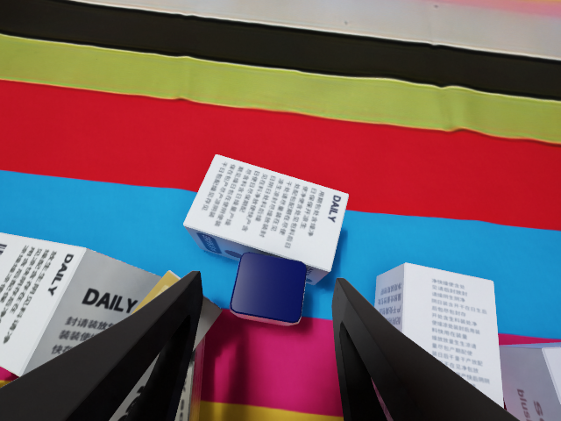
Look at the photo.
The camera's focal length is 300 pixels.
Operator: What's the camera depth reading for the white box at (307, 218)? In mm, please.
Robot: It's roughly 135 mm from the lens.
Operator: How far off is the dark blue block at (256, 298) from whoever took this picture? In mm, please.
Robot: 112 mm, roughly.
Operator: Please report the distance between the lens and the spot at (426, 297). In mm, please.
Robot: Roughly 130 mm from the viewpoint.
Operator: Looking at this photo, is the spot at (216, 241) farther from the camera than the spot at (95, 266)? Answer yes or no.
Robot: yes
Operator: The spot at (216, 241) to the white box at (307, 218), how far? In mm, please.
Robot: ~44 mm
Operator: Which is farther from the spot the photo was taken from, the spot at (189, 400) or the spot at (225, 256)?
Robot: The spot at (225, 256) is deeper.
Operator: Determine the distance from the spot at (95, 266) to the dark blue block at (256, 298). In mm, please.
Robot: Best guess: 58 mm.
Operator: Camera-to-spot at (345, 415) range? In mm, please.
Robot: 86 mm or so.
